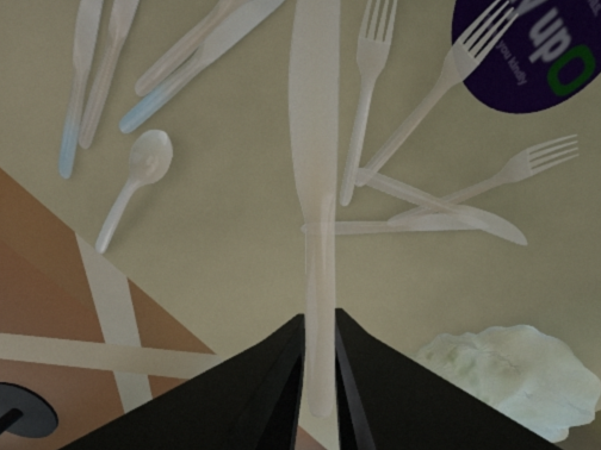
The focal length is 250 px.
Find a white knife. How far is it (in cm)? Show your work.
Location: (322, 138)
Edge pixels: (295, 187), (336, 188)
Apparent span = √((336 - 295)² + (188 - 187)²) = 41 px
Real span ≈ 1.4 cm
Distance from the camera = focal length × real span / apparent span = 250 × 1.4 / 41 = 8.5 cm
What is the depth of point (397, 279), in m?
0.247
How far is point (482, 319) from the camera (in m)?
0.258
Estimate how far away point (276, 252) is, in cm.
24.3
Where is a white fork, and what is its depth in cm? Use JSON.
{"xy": [458, 68], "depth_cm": 18.3}
